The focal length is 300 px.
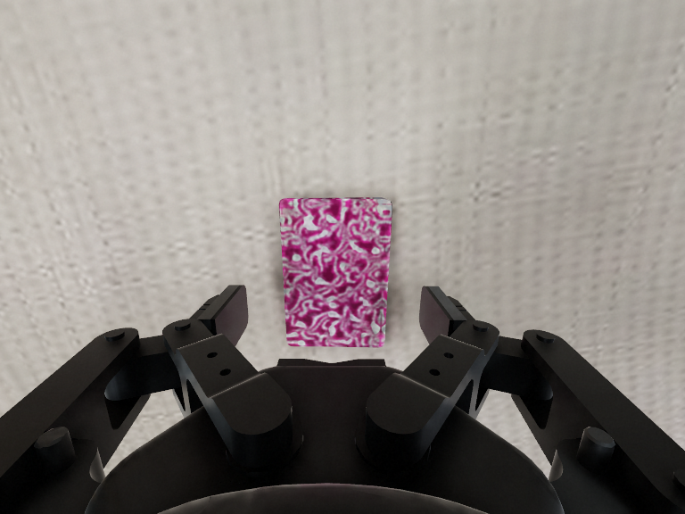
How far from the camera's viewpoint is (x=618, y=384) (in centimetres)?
19.8

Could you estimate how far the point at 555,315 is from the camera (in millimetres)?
183

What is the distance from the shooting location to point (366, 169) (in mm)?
157

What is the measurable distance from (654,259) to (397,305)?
0.493 ft

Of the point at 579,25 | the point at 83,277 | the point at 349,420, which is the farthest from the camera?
the point at 83,277

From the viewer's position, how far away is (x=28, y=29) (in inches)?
5.38

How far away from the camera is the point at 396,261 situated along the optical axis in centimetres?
17.1

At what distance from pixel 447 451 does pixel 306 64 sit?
0.159 metres

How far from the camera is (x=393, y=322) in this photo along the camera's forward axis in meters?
0.182

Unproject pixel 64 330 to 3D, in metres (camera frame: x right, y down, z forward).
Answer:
(-0.167, 0.044, 0.180)

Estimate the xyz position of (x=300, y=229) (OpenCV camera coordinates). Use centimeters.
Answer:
(-2.3, -1.4, 15.9)

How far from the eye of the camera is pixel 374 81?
0.145 meters

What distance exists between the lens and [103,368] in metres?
0.079

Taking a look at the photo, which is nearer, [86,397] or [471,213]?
[86,397]

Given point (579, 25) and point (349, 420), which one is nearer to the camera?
point (349, 420)

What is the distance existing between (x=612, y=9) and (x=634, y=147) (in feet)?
0.216

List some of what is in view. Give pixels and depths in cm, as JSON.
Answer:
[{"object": "pink patterned cards", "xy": [348, 246], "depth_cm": 16.2}]

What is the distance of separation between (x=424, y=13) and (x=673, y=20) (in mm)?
117
